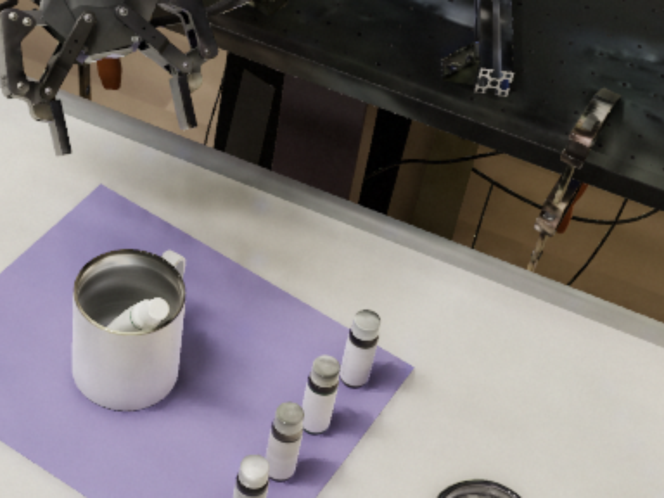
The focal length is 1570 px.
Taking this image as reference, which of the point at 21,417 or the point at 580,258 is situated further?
the point at 580,258

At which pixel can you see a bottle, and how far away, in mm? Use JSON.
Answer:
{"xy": [324, 405], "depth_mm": 1207}

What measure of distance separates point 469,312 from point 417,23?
282 millimetres

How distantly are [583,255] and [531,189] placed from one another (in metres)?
0.15

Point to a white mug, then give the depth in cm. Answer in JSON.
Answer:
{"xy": [132, 277], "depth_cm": 123.3}

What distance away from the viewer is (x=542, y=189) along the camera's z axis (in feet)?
8.18

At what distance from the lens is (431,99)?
1392mm

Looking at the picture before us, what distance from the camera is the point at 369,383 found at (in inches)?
50.44

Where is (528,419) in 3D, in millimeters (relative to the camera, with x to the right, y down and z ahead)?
(161, 139, 1282)

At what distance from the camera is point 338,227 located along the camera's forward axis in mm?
1395

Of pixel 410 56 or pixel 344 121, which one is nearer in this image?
pixel 410 56

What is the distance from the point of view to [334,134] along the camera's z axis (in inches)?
60.25

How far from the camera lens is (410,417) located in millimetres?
1267

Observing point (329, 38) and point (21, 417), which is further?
point (329, 38)

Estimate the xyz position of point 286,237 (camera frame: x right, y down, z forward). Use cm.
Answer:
(-4.0, -1.0, 137.9)

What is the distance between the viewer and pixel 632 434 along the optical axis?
128.5 cm

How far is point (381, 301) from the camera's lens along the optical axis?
1344 millimetres

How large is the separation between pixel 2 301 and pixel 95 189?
0.15 meters

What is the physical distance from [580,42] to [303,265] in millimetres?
344
